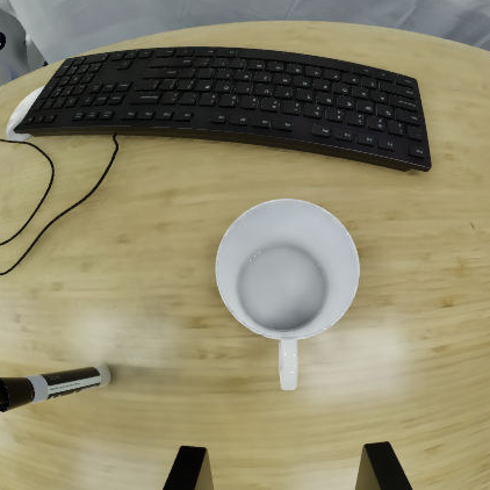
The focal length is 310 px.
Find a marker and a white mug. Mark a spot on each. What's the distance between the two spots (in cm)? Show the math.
Marker: at (71, 381), depth ≈ 15.8 cm
White mug: at (272, 278), depth ≈ 22.1 cm
Offset across the image ≈ 14.6 cm
Depth offset = 22.1 - 15.8 = 6.3 cm
Total distance = sqrt(offset across the image^2 + depth offset^2) = sqrt(14.6^2 + 6.3^2) = 15.9 cm
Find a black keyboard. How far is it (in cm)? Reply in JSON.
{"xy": [252, 103], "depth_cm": 24.7}
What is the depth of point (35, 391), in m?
0.122
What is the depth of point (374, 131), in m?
0.244
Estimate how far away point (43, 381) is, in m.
0.132
